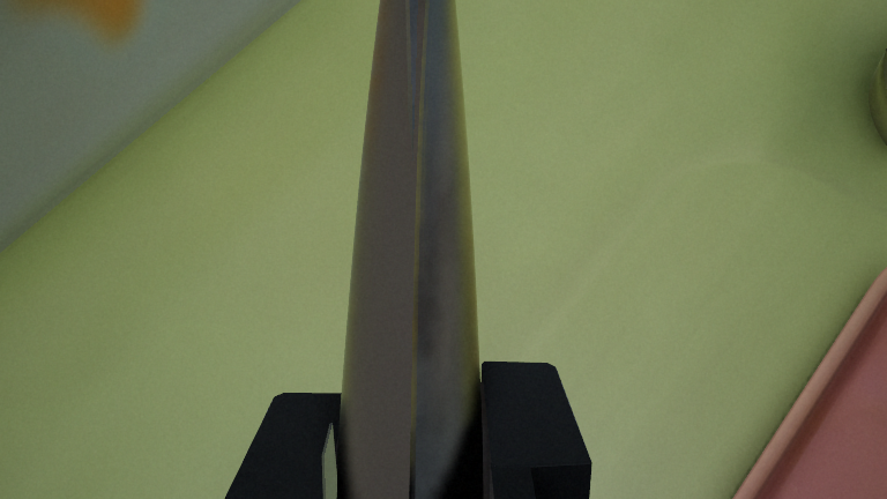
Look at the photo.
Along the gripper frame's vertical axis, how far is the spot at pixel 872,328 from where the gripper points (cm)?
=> down: 6.2
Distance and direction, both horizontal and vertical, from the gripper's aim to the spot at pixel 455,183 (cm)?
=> right: 0.4 / up: 2.4
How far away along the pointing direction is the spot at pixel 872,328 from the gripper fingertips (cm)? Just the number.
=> 17.9
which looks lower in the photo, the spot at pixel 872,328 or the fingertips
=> the fingertips
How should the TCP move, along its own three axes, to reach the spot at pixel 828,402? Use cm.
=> right: 12.1 / down: 8.0 / forward: 16.2
